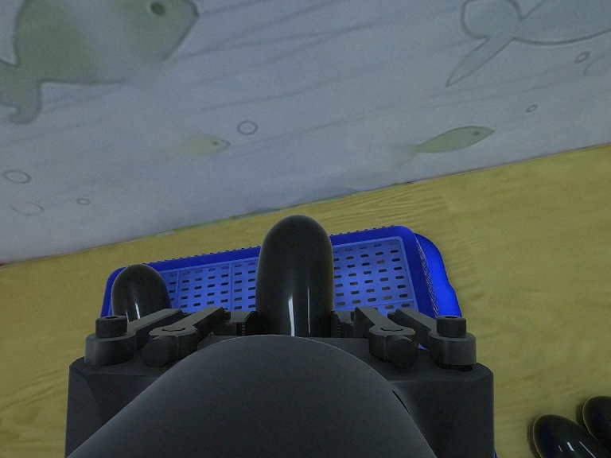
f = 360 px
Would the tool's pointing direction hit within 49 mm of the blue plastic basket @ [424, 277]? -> No
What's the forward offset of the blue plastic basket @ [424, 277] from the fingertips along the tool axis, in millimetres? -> 80 mm
